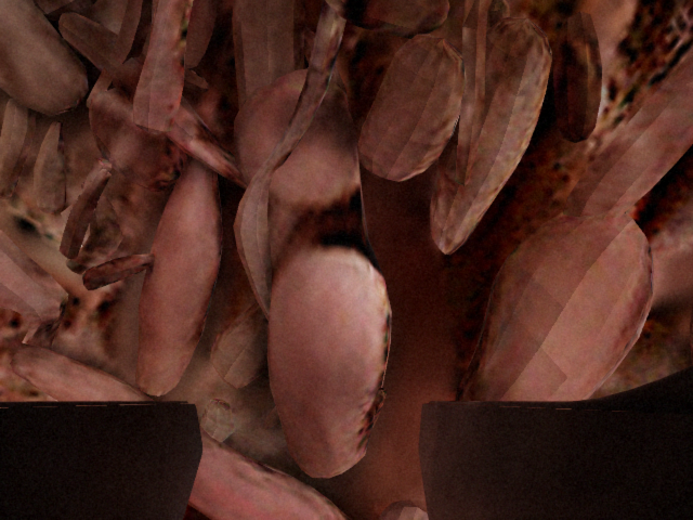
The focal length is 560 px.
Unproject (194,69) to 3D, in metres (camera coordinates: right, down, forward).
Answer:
(-0.030, -0.037, 0.110)

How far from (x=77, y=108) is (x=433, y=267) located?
0.080 metres

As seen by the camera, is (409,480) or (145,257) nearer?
(145,257)

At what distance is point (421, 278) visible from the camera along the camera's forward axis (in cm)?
12.2

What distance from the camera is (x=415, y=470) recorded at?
135mm

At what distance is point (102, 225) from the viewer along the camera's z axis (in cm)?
11.3

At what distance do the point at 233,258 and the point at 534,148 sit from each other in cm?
6.6

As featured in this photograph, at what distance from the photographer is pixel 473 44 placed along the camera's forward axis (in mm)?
79

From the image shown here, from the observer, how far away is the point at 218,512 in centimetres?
12.2

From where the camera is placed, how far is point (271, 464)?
135mm

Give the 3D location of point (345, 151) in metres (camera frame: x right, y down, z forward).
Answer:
(0.000, -0.019, 0.100)

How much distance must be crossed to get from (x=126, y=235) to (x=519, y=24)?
8.7 cm

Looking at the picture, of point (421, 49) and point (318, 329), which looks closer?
point (421, 49)

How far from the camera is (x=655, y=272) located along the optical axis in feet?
0.397

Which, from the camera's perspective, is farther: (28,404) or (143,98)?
(143,98)

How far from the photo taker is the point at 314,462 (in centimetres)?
11.5

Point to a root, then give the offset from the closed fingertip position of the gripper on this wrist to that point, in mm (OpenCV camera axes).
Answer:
(326, 385), offset (3, -6, 6)

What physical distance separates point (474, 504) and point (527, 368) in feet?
0.135
